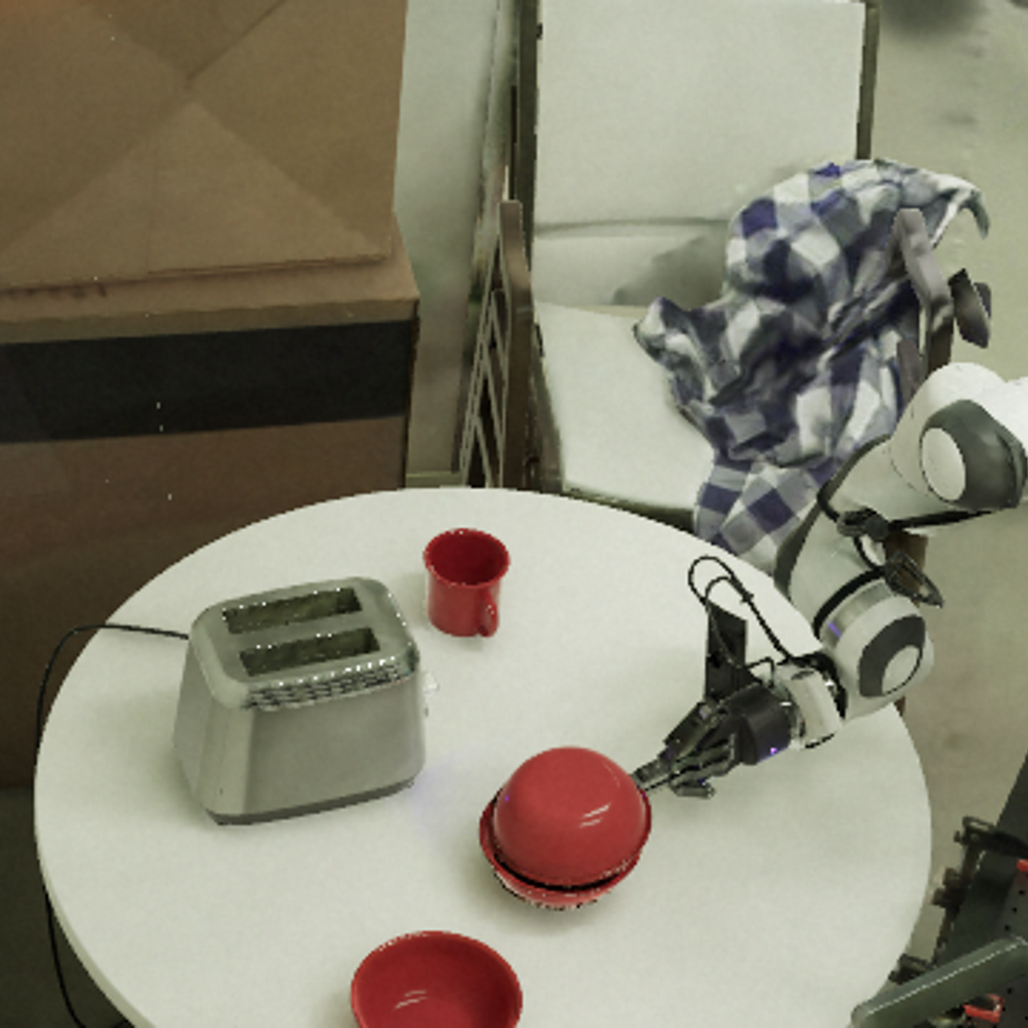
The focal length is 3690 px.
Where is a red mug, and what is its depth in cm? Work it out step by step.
Position in the image: (472, 612)
Edge pixels: (459, 636), (469, 528)
Size in the image = sqrt((469 - 459)**2 + (636 - 528)**2) = 108 px
Real size ~ 11.6 cm
Distance = focal length * real size / size in the image = 3690 * 11.6 / 108 = 396.3 cm
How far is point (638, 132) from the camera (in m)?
4.63
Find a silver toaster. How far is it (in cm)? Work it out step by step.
Position in the image: (301, 732)
Edge pixels: (174, 725), (433, 673)
Size in the image = sqrt((433 - 174)**2 + (725 - 673)**2) = 264 px
Real size ~ 26.7 cm
Distance = focal length * real size / size in the image = 3690 * 26.7 / 264 = 373.2 cm
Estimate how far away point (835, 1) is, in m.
4.58
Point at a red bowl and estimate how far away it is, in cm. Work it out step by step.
Position in the image: (549, 823)
Edge pixels: (517, 872), (622, 767)
Size in the image = sqrt((622 - 517)**2 + (872 - 767)**2) = 148 px
Real size ~ 14.6 cm
Distance = focal length * real size / size in the image = 3690 * 14.6 / 148 = 364.0 cm
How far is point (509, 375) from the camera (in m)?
4.35
